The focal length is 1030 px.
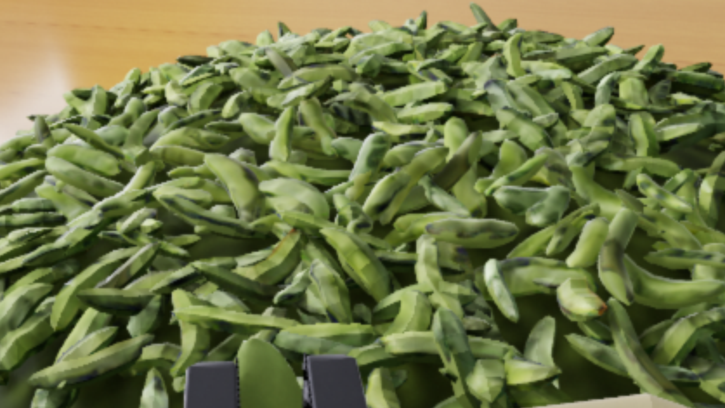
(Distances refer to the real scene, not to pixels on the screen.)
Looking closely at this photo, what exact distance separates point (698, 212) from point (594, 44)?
8.72 inches

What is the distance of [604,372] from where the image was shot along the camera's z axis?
0.412 m

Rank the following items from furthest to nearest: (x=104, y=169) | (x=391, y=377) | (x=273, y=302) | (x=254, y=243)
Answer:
(x=104, y=169) > (x=254, y=243) > (x=273, y=302) > (x=391, y=377)

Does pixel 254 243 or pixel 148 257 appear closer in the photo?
pixel 148 257

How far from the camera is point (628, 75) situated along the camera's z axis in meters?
0.581

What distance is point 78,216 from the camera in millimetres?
496

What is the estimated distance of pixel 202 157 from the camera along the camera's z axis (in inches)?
20.80

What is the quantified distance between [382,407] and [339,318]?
1.95 inches

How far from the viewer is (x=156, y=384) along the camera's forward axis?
39.7 cm

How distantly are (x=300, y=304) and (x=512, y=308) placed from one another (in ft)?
0.274

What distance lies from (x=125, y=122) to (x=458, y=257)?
0.723 ft

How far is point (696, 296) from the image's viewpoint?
41.1 cm

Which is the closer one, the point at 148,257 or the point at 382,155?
the point at 148,257

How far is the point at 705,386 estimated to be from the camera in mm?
388

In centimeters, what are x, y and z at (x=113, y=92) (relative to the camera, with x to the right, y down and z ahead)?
(-16.0, -7.1, 64.9)

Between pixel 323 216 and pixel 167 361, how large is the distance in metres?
0.100

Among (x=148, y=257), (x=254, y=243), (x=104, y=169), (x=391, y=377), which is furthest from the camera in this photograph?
(x=104, y=169)

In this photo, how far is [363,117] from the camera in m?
0.542

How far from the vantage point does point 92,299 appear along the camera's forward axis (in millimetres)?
408

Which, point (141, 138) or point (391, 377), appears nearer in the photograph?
point (391, 377)

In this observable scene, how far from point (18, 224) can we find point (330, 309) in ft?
0.594

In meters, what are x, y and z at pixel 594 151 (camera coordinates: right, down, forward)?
(0.109, -0.025, 0.497)

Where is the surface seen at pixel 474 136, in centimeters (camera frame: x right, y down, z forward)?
(5.3, -3.2, 49.9)
